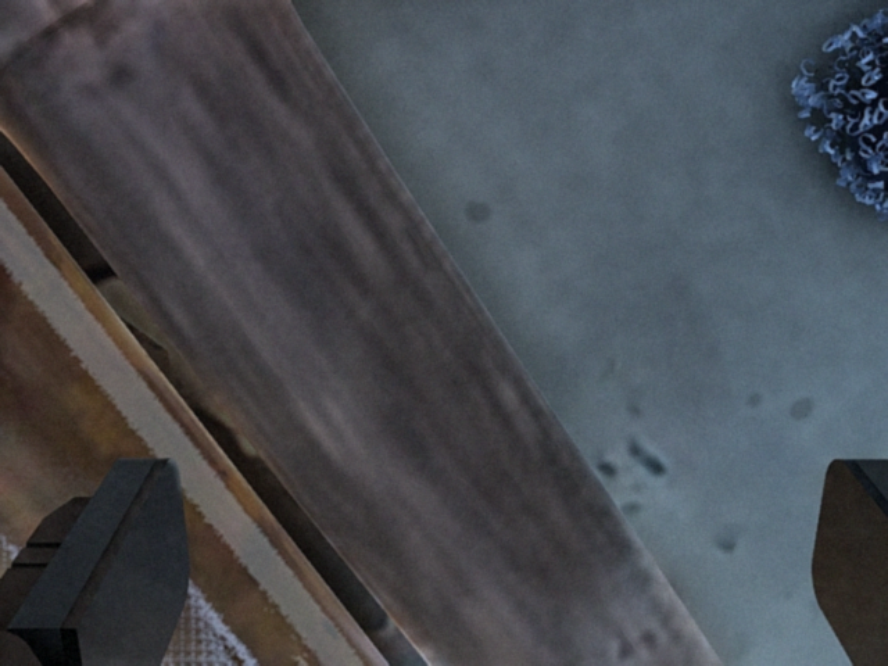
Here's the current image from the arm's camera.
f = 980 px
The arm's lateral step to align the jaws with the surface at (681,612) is 6.5 centimetres right.
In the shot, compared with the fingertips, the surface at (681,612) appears lower.
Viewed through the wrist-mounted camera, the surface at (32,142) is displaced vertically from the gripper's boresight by 3.0 centimetres up.
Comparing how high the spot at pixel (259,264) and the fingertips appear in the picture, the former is higher.
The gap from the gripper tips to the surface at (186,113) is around 12.6 centimetres.
